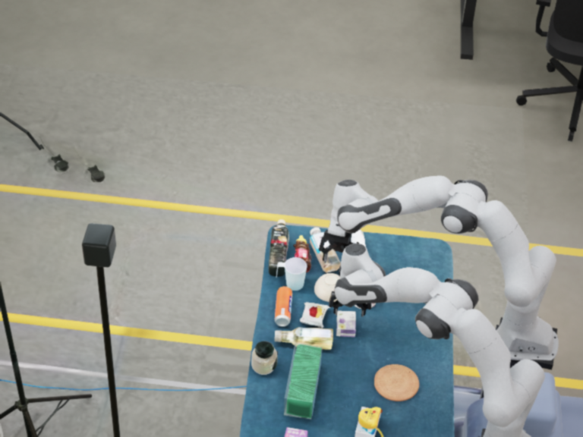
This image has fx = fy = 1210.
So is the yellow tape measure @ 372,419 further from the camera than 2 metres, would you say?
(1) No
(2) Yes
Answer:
2
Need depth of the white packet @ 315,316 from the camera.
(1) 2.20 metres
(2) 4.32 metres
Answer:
2
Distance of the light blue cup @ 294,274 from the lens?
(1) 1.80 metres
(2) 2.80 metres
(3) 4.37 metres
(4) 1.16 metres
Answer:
3
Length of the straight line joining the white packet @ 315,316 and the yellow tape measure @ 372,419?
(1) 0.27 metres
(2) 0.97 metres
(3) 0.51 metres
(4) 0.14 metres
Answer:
3
